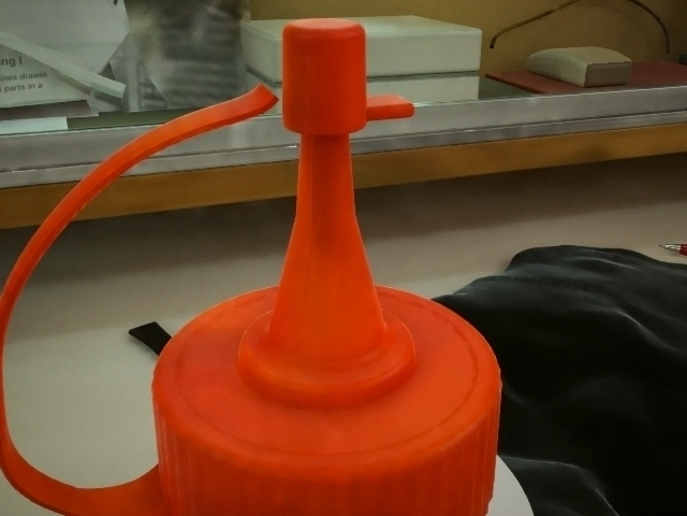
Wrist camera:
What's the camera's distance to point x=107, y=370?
Looks like 45.8 cm.
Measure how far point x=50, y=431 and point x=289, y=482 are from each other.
The distance is about 37.0 cm.
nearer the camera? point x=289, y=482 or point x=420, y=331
That's point x=289, y=482.
